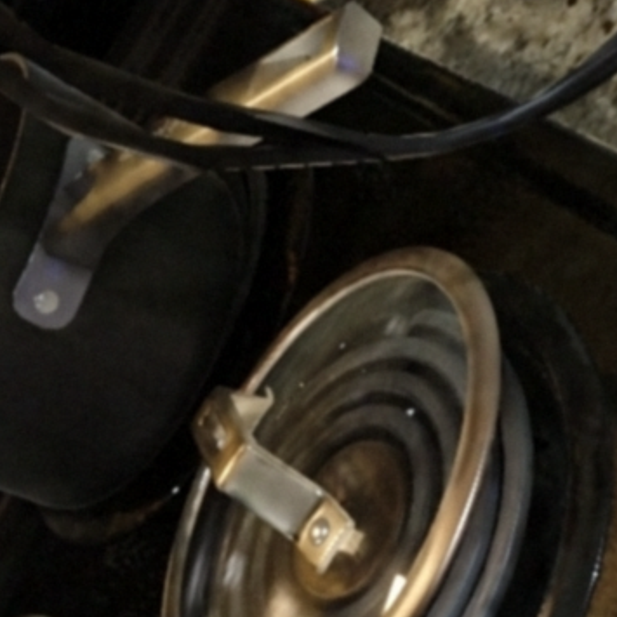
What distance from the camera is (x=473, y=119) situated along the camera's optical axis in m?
0.433

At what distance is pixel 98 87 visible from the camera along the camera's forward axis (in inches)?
8.43

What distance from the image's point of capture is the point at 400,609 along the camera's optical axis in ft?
1.046

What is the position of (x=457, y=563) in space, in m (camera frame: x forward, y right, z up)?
(0.334, 0.042, -0.072)

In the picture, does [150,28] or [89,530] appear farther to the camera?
[150,28]

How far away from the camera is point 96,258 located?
442mm

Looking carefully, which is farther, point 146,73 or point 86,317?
point 146,73

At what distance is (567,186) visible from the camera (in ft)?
1.240

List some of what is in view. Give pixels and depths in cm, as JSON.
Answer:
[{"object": "saucepan", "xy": [77, 301], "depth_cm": 45.2}, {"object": "clear glass lid", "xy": [331, 504], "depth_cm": 35.5}]

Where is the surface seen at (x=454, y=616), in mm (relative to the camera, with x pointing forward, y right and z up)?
(330, 40, -85)

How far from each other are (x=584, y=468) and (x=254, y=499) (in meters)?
0.099

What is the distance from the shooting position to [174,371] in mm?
481

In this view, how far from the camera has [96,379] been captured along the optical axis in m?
0.467

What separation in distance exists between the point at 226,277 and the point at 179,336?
34 mm

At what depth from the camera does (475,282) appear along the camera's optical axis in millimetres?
368

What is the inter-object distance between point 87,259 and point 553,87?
8.01 inches

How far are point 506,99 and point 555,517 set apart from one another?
0.483 feet
